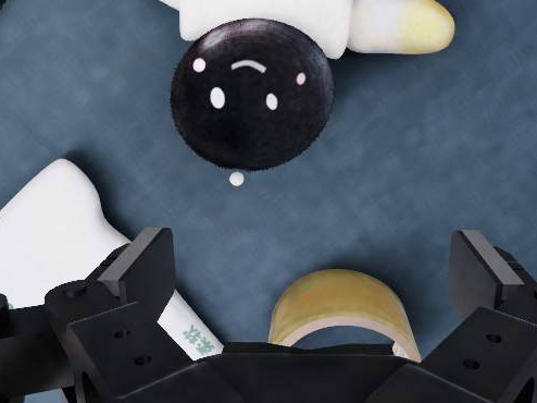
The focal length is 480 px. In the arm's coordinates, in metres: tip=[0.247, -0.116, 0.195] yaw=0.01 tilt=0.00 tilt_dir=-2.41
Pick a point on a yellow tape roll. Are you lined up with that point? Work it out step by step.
Yellow tape roll: at (375, 301)
Going straight down, the gripper lands at: (314, 153)
Gap right in the image ≈ 0.037 m
Gap up in the image ≈ -0.079 m
Image right, in the arm's axes = (cos(yaw), sin(yaw)) = (cos(0.01), sin(0.01)) = (1.000, 0.010)
Image up, in the arm's axes = (-sin(yaw), cos(yaw)) = (-0.010, 1.000)
Move = gap right × image right + gap up × image up = 0.037 × (1.000, 0.010) + (-0.079) × (-0.010, 1.000) = (0.038, -0.079) m
Target = tip + move = (0.247, -0.116) + (0.038, -0.079) = (0.285, -0.195) m
Length of the move = √(0.038² + (-0.079)²) = 0.088 m
Lined up (within 0.02 m)? 0.088 ≥ 0.02, so no
